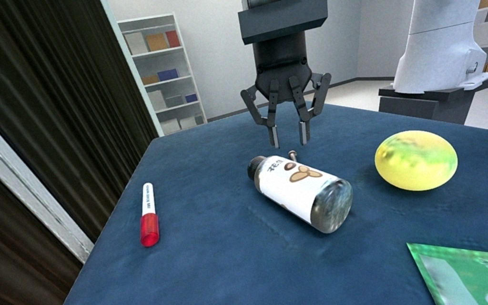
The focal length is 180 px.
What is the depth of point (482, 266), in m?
0.130
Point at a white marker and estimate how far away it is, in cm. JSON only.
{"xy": [147, 203], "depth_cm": 26.3}
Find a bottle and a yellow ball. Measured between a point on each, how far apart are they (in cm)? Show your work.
Bottle: at (309, 203), depth ~ 16.8 cm
Yellow ball: at (437, 158), depth ~ 17.1 cm
Difference in the image plane ~ 13.2 cm
Depth difference = 17.1 - 16.8 = 0.3 cm
Distance = sqrt(difference in the image plane**2 + depth difference**2) = sqrt(13.2**2 + 0.3**2) = 13.2 cm
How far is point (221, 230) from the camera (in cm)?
21.3
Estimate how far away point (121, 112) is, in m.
0.743
